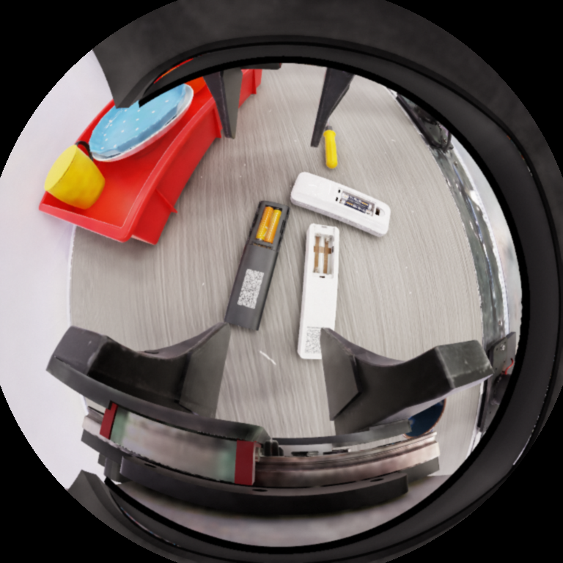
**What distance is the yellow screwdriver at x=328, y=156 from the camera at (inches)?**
Close to 9.9 in.

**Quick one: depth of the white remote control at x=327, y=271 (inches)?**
The white remote control at x=327, y=271 sits about 9.1 in away.

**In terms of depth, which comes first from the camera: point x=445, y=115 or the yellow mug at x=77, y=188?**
Point x=445, y=115.

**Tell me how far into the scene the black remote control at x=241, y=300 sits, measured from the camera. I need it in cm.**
The depth is 21.7 cm.

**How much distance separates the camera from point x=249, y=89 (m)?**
Depth: 0.268 m.

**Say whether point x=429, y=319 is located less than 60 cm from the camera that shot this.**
Yes.

